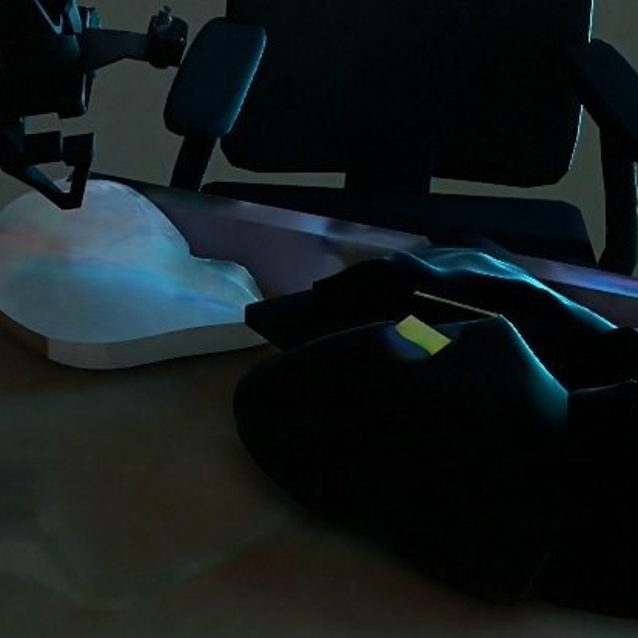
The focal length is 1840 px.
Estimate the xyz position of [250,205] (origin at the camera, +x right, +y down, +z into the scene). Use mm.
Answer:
(-56, -93, 1514)

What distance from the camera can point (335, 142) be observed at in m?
1.992

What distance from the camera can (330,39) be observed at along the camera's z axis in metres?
1.931

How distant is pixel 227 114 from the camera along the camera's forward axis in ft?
5.721

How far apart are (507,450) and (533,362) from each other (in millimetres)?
69

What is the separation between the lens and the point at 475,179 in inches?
79.91

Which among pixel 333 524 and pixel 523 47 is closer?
pixel 333 524

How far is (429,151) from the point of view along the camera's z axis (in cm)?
200.2

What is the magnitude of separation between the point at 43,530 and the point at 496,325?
34.3cm

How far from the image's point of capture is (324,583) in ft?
4.124

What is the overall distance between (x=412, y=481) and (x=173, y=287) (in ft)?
0.878

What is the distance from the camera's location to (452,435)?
4.144 feet

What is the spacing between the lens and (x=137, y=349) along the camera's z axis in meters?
1.402

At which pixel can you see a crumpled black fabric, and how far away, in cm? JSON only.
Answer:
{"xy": [455, 480], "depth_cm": 126.2}

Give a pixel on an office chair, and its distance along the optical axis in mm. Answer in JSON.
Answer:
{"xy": [423, 65], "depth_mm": 1954}

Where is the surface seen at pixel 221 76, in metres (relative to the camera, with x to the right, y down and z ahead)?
(-0.095, -0.238, 1.800)

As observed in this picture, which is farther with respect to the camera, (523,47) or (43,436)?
(523,47)

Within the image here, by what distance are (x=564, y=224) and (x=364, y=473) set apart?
78.5 centimetres

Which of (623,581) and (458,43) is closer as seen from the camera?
(623,581)
